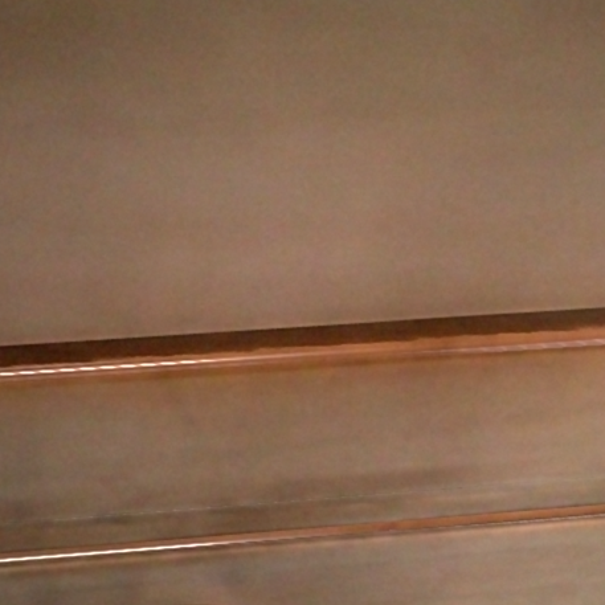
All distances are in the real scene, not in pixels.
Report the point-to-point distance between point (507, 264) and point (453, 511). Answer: 53 mm or so.
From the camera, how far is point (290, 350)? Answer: It's 95 mm away.
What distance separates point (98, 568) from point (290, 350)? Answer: 51 mm
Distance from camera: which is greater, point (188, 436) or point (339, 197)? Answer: Point (188, 436) is further away.
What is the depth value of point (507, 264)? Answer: Roughly 87 mm from the viewpoint.
